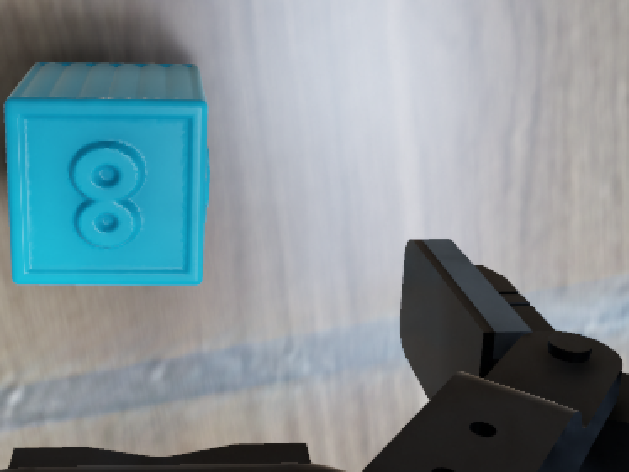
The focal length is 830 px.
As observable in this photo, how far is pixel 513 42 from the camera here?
0.283 meters

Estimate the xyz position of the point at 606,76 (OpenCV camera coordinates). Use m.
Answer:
(0.097, -0.054, 0.294)

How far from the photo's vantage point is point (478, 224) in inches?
12.09

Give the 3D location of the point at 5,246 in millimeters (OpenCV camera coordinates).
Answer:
(-107, 4, 280)

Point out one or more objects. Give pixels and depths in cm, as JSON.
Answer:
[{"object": "teal cube", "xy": [100, 141], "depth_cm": 21.6}]

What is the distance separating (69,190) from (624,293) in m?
0.209

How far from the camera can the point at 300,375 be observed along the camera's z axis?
319 millimetres

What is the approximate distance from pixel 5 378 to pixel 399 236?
15.2 centimetres

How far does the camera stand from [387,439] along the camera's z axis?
33.6 cm

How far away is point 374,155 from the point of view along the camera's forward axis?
29.0 cm

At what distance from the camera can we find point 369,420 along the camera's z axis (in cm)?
33.1

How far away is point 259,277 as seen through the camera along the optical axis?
0.301 meters

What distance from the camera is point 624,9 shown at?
28.6 centimetres

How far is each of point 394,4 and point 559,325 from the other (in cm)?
13.6

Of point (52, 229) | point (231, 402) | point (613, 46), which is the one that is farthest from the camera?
point (231, 402)

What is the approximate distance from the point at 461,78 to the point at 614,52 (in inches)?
2.02

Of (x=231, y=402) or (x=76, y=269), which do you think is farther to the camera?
(x=231, y=402)
